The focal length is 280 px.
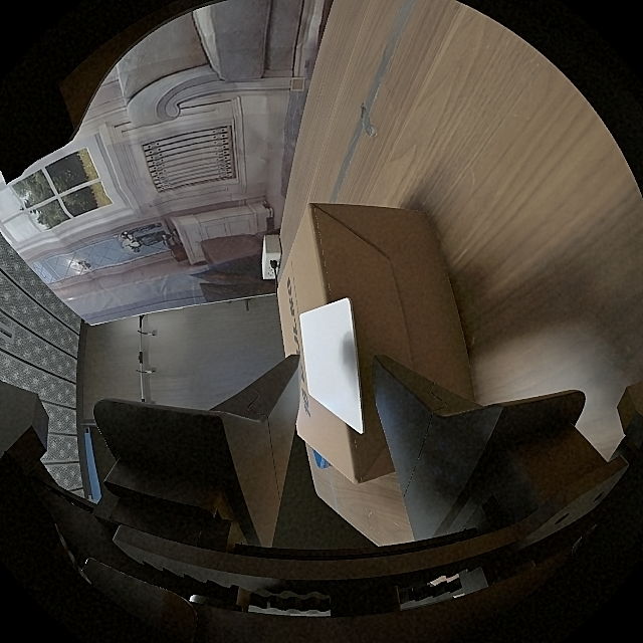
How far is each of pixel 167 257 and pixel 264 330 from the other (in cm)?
134.4

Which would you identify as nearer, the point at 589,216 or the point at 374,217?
the point at 589,216

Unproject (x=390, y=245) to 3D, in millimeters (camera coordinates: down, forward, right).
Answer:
(-44, 153, 40)

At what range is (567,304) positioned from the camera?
0.284 ft

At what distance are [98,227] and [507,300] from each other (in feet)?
2.66

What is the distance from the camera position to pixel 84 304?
0.77 metres

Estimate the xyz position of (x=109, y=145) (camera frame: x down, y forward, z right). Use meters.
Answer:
(-0.349, 0.349, -0.420)

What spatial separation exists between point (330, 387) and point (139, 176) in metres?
0.61

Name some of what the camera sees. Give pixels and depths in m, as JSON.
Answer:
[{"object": "white power outlet box", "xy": [270, 248], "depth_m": 0.746}, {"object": "white card", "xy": [333, 347], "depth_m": 0.125}]

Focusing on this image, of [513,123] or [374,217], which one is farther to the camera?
[374,217]

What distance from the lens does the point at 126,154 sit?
0.39m

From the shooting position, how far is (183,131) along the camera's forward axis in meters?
0.40

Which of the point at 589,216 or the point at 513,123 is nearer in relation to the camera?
the point at 589,216

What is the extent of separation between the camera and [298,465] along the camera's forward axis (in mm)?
1635

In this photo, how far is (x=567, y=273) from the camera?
3.34 inches

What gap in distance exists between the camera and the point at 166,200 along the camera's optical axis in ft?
1.78

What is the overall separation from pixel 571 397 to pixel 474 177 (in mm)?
138

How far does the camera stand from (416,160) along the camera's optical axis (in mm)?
172
